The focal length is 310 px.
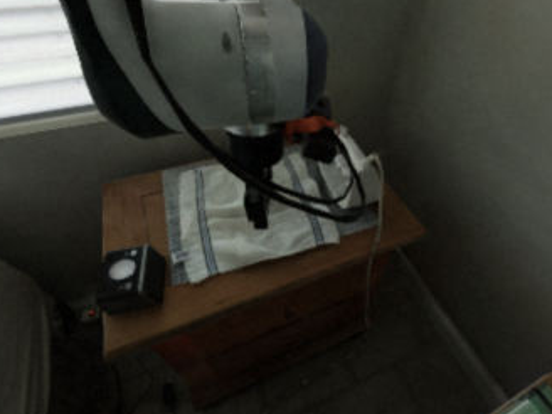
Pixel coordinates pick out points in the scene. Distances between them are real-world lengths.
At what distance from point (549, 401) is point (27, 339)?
0.989 m

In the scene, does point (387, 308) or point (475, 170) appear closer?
point (475, 170)

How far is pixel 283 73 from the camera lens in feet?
0.741

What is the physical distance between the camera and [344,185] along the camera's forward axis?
2.196ft

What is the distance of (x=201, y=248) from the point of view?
26.17 inches

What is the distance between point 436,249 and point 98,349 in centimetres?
122.0

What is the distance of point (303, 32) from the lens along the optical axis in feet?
0.729

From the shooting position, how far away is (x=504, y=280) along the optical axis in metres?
0.803

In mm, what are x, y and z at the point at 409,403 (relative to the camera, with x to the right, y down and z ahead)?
(450, 628, 981)

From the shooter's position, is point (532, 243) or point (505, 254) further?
point (505, 254)

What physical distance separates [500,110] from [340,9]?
46.2cm

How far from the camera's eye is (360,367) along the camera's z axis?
106.2 centimetres

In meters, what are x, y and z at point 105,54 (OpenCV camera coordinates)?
(-0.098, -0.092, 0.201)

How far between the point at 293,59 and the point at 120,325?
0.537m

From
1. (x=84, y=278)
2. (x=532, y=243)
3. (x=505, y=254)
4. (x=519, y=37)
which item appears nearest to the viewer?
(x=519, y=37)

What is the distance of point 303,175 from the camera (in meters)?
0.789

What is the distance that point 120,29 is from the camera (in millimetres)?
191

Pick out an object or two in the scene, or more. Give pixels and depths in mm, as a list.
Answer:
- wooden furniture [285, 334]: 886 mm
- grey woven placemat [174, 214]: 733 mm
- black box [123, 291]: 545 mm
